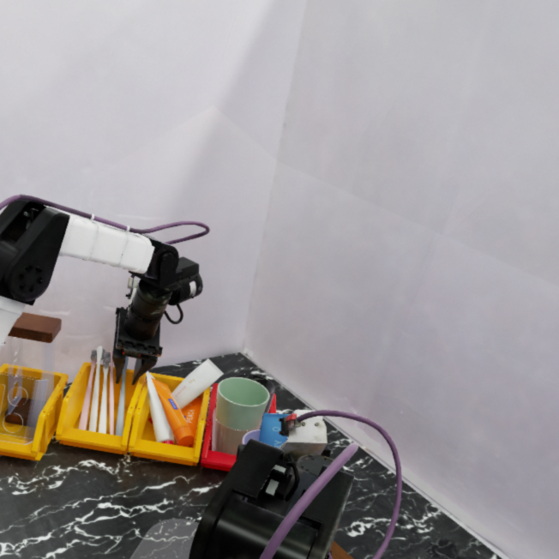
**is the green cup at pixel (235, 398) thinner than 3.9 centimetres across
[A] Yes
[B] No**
[B] No

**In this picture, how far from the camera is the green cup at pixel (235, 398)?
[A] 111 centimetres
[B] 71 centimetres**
[A] 111 centimetres

